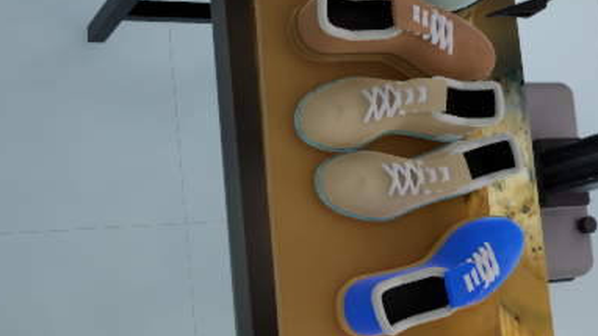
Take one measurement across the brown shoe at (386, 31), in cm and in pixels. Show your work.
Actual size ≈ 26.3 cm
Opposite edges: (291, 14), (494, 51)
Apparent size = √((494 - 291)² + (51 - 14)²) = 206 px
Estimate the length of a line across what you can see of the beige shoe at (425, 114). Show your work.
Actual size ≈ 25.5 cm
Opposite edges: (294, 114), (502, 114)
Apparent size = 502 - 294 = 208 px
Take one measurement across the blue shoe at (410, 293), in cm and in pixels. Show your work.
Actual size ≈ 26.0 cm
Opposite edges: (344, 329), (522, 234)
Apparent size = √((522 - 344)² + (329 - 234)²) = 202 px
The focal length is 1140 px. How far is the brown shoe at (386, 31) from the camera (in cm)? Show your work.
Distance from the camera = focal length · actual size / apparent size = 1140 · 26.3 / 206 = 145.5 cm
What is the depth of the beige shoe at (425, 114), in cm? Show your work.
Distance from the camera = focal length · actual size / apparent size = 1140 · 25.5 / 208 = 139.8 cm
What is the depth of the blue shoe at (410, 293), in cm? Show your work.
Distance from the camera = focal length · actual size / apparent size = 1140 · 26.0 / 202 = 146.7 cm
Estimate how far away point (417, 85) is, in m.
1.351
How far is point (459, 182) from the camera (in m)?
1.351
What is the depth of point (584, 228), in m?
2.652
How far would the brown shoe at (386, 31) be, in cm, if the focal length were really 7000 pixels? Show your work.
Distance from the camera = focal length · actual size / apparent size = 7000 · 26.3 / 206 = 893.7 cm
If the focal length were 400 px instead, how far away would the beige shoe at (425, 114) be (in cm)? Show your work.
Distance from the camera = focal length · actual size / apparent size = 400 · 25.5 / 208 = 49.0 cm
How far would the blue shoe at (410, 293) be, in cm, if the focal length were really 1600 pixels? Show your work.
Distance from the camera = focal length · actual size / apparent size = 1600 · 26.0 / 202 = 205.9 cm
